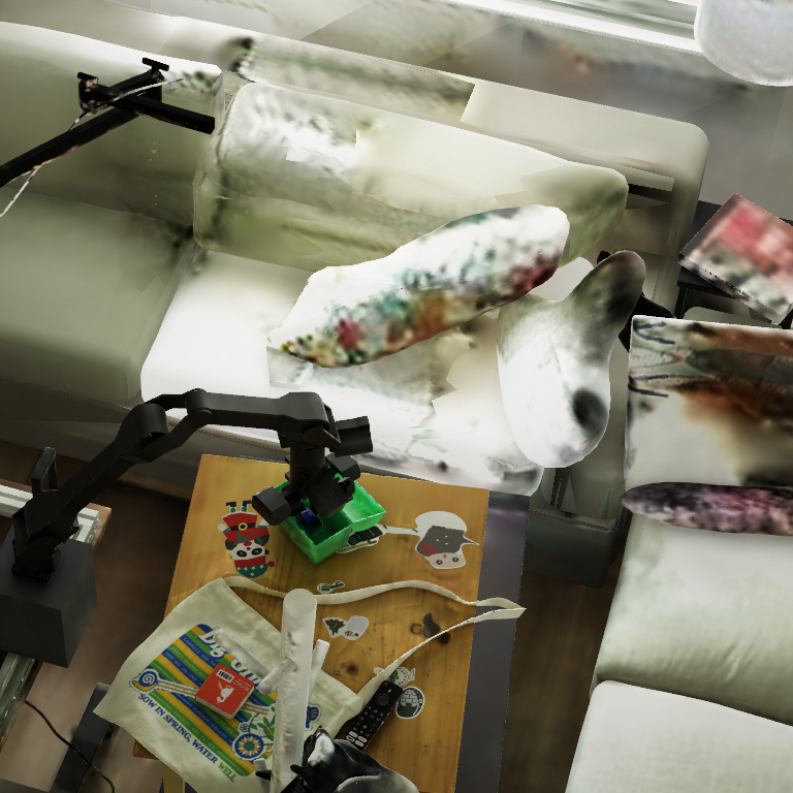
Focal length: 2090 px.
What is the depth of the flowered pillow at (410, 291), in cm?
439.6
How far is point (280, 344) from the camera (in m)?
4.435
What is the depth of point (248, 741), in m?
3.233
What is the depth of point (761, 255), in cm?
444.6
